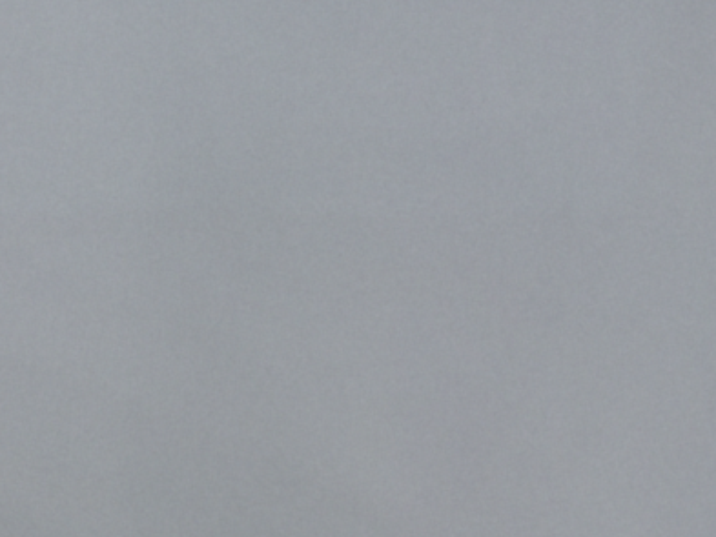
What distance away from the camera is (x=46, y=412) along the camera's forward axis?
9.54 inches

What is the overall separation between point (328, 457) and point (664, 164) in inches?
1.95

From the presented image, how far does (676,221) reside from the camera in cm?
19.3

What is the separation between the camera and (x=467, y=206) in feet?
0.673

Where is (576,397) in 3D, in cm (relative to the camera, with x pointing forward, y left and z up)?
(20.3, -2.0, -1.2)

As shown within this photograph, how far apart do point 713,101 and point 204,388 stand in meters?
0.066

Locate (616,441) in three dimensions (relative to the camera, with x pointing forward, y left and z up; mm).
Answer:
(202, -23, -16)

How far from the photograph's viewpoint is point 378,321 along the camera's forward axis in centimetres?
21.4

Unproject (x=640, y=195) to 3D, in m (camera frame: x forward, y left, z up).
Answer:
(0.195, -0.025, 0.006)

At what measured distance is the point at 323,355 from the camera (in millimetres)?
219

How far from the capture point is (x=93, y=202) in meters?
0.231

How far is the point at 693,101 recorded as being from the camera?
0.623 ft

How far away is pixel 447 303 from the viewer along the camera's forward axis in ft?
0.685

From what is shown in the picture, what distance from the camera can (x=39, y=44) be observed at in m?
0.230
